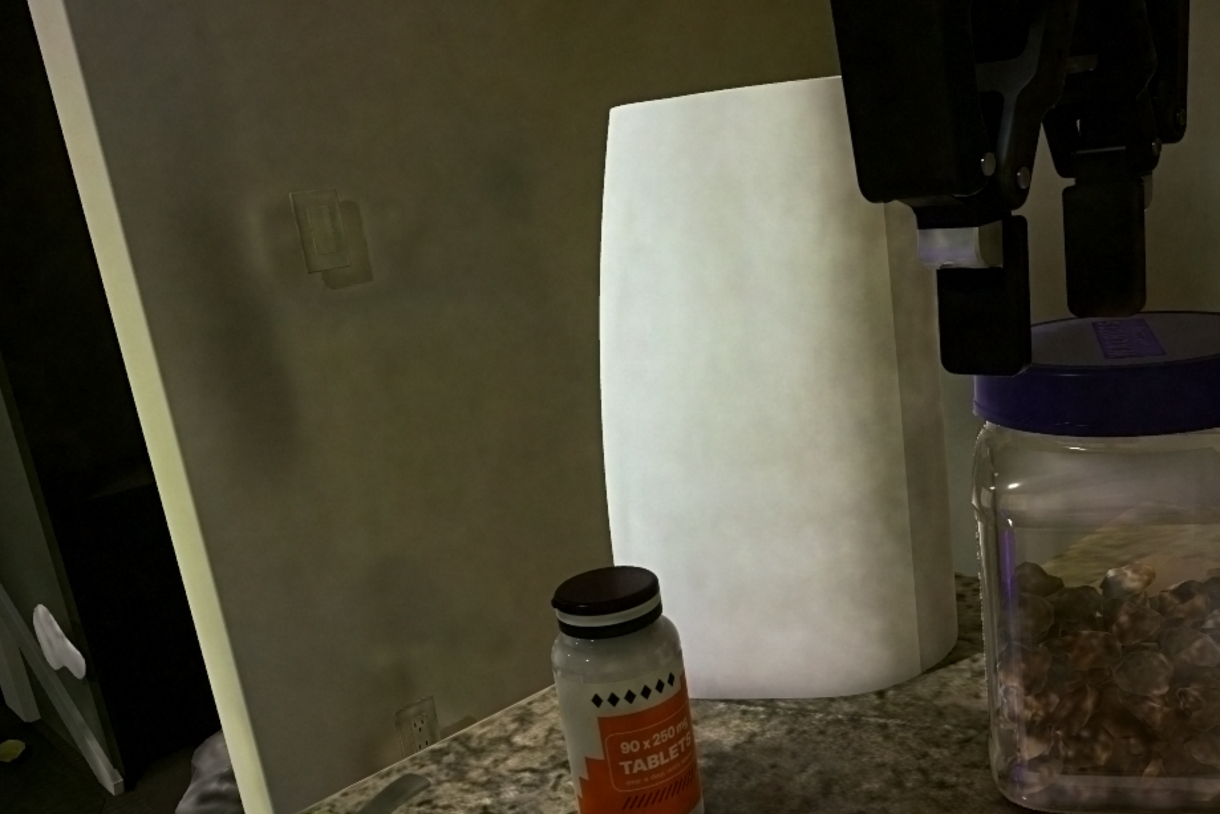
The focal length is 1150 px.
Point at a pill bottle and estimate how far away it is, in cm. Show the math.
Location: (624, 809)
Edge pixels: (567, 750), (692, 728)
Apparent size = √((692 − 567)² + (750 − 728)²) = 127 px
Physical size ≈ 4.9 cm
Depth = focal length × physical size / apparent size = 1150 × 4.9 / 127 = 44.4 cm
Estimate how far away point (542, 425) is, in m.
1.99
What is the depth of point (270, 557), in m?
1.68
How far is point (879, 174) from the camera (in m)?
0.25
